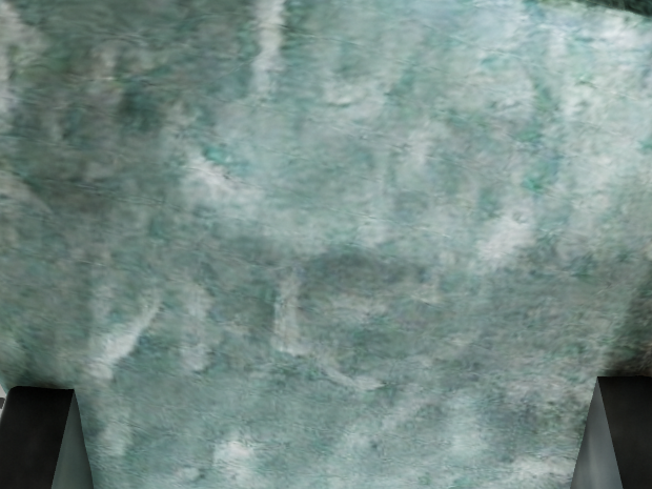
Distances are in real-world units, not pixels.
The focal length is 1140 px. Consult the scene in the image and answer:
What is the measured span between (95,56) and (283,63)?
14 millimetres

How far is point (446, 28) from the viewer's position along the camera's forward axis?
83mm

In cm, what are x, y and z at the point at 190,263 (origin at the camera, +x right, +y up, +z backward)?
(-1.2, -0.2, -9.8)

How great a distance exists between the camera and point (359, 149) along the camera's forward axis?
9.0cm

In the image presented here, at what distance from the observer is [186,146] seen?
0.292 feet

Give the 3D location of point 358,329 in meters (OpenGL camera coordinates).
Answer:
(0.003, -0.008, -0.104)

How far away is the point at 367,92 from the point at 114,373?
0.129 feet

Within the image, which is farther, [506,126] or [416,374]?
[416,374]

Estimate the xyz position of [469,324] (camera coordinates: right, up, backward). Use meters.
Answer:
(0.013, -0.007, -0.104)

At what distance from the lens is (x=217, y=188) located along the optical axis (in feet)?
0.303

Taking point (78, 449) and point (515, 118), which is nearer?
point (515, 118)

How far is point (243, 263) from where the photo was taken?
9.8cm

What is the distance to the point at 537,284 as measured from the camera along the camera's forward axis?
0.100m

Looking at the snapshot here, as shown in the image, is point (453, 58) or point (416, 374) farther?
point (416, 374)

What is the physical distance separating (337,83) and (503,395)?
0.040 metres

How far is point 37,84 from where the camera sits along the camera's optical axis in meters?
0.085

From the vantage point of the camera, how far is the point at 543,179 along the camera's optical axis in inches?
3.64

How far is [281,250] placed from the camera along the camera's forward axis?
0.097m

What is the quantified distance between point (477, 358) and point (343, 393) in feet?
0.044

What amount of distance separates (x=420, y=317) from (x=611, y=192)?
21 millimetres
